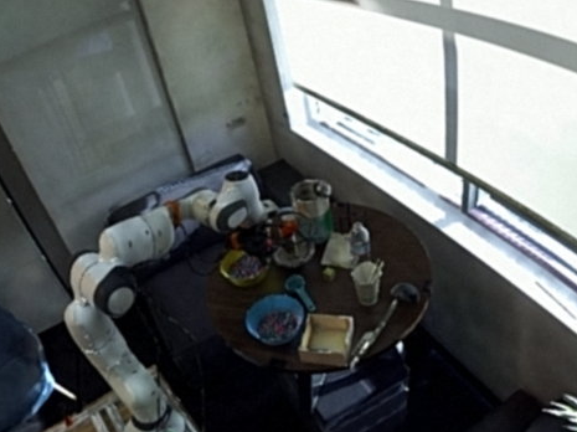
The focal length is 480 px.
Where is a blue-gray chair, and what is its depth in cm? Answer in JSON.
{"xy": [6, 361], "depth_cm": 256.5}
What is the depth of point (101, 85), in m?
2.50
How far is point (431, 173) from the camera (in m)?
2.16
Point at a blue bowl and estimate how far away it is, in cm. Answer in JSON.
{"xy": [279, 306], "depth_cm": 147.5}
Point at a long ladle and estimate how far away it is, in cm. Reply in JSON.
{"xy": [403, 289], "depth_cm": 136.2}
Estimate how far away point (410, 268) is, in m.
1.51
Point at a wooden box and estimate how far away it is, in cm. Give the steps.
Location: (329, 338)
Edges: (301, 337), (350, 341)
Apparent size = √((350 - 301)² + (341 - 337)²) = 49 px
Real size ≈ 14.1 cm
Depth = focal length × real size / apparent size = 480 × 14.1 / 49 = 138.1 cm
